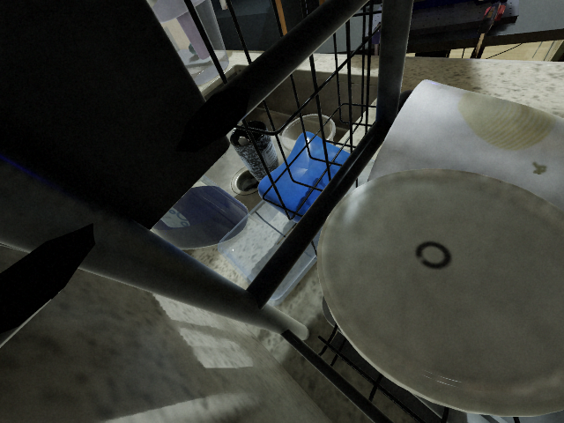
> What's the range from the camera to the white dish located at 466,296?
about 76 mm
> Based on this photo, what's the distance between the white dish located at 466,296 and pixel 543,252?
about 31 mm
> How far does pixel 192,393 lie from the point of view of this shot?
about 90 mm
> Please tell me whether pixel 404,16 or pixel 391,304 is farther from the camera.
pixel 404,16
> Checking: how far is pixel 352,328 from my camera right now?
about 80 mm
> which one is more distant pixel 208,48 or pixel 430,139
pixel 430,139
